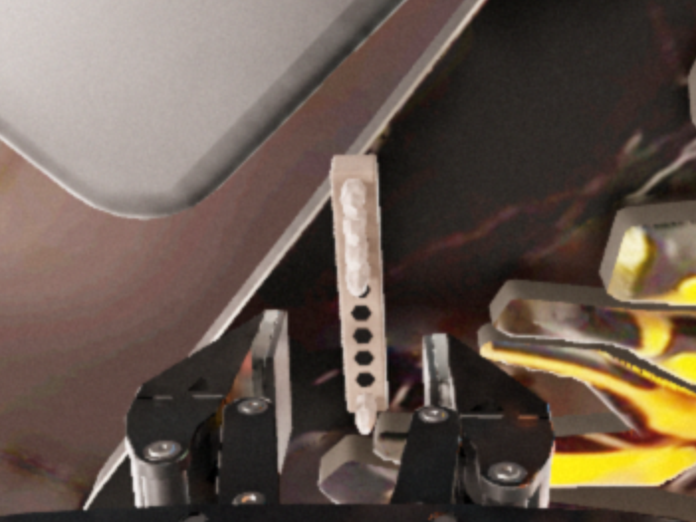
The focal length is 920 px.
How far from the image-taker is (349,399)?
0.277 metres

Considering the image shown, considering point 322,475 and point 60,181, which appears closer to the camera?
point 322,475

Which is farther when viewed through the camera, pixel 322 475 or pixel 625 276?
pixel 322 475

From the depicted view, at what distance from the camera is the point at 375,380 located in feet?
0.895

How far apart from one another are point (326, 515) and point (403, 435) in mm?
205

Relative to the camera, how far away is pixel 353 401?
0.277 m

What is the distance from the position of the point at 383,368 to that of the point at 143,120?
36.1 centimetres

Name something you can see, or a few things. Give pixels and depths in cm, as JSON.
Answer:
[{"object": "bit holder", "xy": [351, 280], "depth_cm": 24.3}]

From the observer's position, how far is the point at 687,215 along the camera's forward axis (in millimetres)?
245

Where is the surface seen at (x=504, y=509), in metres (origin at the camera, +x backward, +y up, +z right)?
(-0.082, -0.022, 0.014)

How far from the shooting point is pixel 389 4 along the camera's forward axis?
1.795 feet

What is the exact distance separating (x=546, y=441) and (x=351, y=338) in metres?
0.140

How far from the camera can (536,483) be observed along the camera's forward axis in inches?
4.77

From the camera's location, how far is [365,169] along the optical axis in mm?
241

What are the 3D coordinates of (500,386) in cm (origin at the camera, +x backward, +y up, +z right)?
(-14.9, -2.0, 2.5)

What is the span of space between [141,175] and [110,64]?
0.074m

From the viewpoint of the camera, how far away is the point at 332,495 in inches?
11.37
